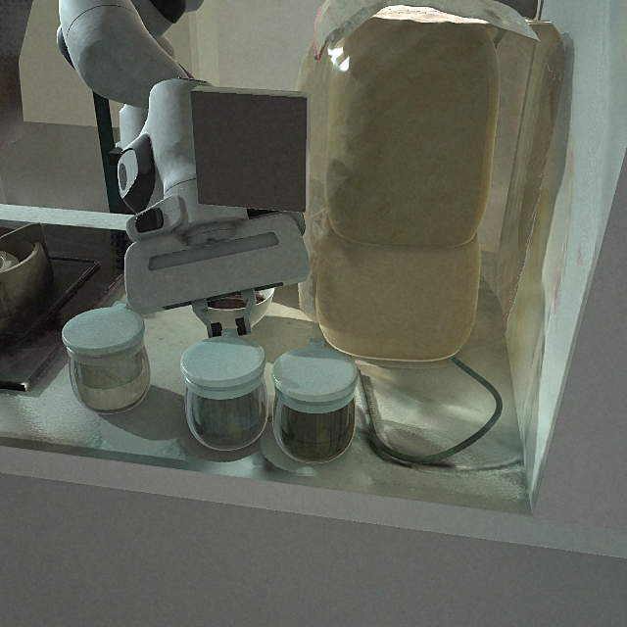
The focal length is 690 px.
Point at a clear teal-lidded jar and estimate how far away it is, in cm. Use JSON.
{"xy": [240, 365], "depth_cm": 67.6}
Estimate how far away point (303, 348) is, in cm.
71.0
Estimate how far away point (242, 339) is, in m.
0.721
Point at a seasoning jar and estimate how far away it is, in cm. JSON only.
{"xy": [101, 347], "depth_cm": 70.5}
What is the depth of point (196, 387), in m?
0.670
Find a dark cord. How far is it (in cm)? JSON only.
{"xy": [362, 390], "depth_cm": 79.2}
